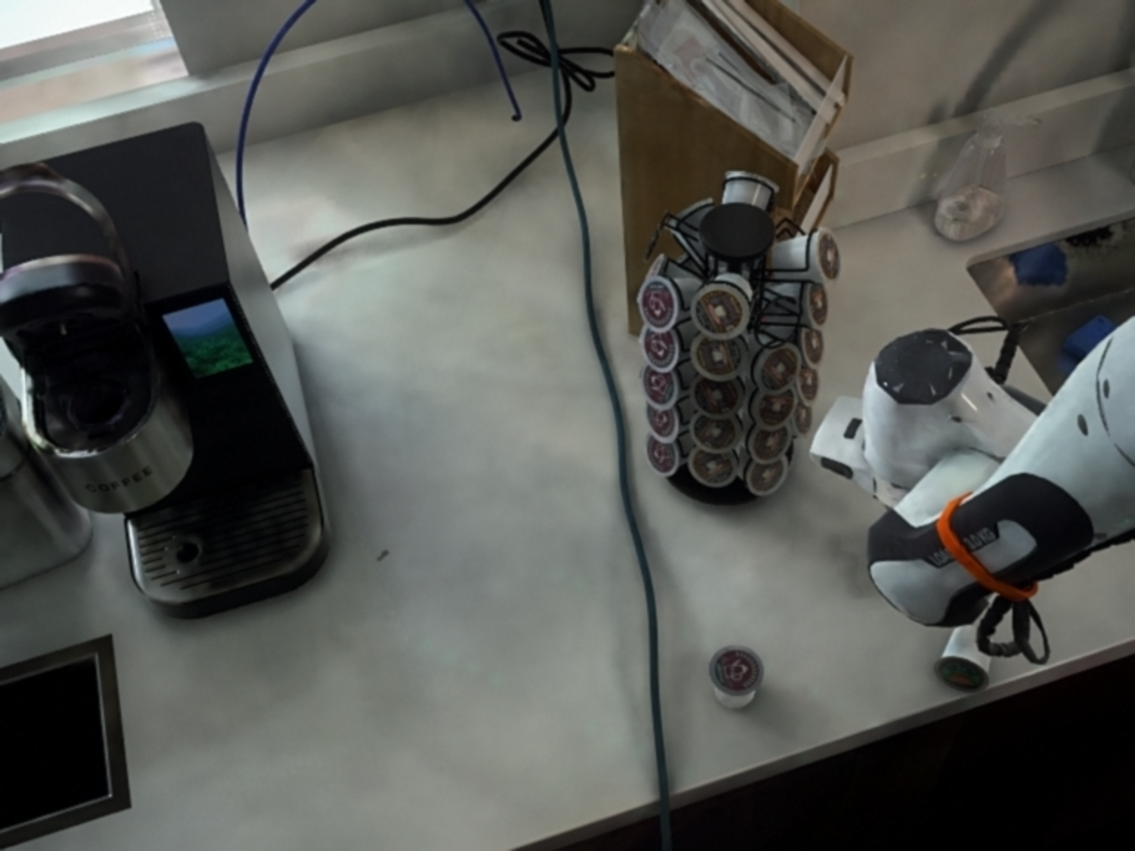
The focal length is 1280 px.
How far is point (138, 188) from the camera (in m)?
1.20
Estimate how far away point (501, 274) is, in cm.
154.5
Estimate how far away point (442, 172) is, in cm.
165.6
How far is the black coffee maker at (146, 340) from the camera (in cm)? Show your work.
True span ≈ 36.5 cm
Opposite edges: (98, 146), (186, 500)
Span in the image = √((186 − 98)² + (500 − 146)²) = 365 px
Distance = focal length × true span / span in the image = 1280 × 36.5 / 365 = 128.0 cm
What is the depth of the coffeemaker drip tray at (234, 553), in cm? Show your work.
True span ≈ 20.5 cm
Opposite edges: (131, 577), (329, 520)
Span in the image = √((329 − 131)² + (577 − 520)²) = 206 px
Distance = focal length × true span / span in the image = 1280 × 20.5 / 206 = 127.4 cm
